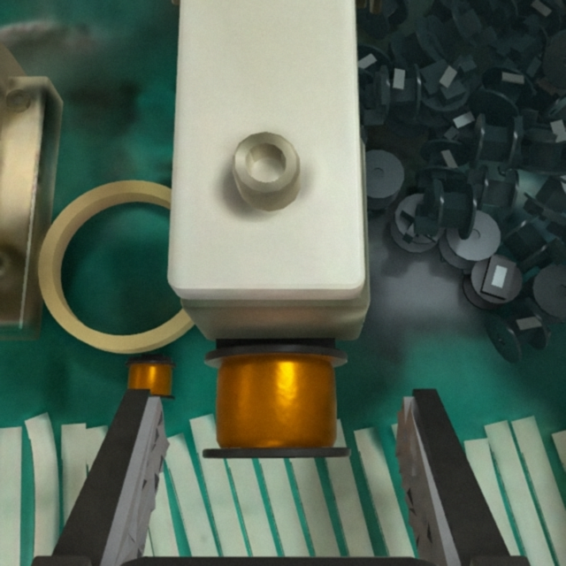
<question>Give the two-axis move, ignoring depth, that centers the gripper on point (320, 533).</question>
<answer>Just 20 mm to the right and 198 mm down.</answer>
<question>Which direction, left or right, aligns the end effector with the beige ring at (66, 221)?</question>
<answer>Easy: left.</answer>
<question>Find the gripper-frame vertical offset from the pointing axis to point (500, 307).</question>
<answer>The up/down offset of point (500, 307) from the tool axis, in the gripper's frame, is 109 mm down.</answer>
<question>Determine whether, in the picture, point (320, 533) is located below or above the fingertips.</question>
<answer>In the picture, point (320, 533) is below the fingertips.</answer>
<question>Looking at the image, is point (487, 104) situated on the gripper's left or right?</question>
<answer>It's right for point (487, 104).</answer>
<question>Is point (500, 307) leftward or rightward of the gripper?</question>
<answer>From what I can see, right.</answer>
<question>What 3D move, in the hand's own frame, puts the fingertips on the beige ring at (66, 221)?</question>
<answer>The fingertips will meet the beige ring at (66, 221) after a gripper-frame move of 127 mm to the left, 66 mm down and 243 mm forward.</answer>
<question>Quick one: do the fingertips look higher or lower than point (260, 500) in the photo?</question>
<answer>In the photo, the fingertips appear higher than point (260, 500).</answer>
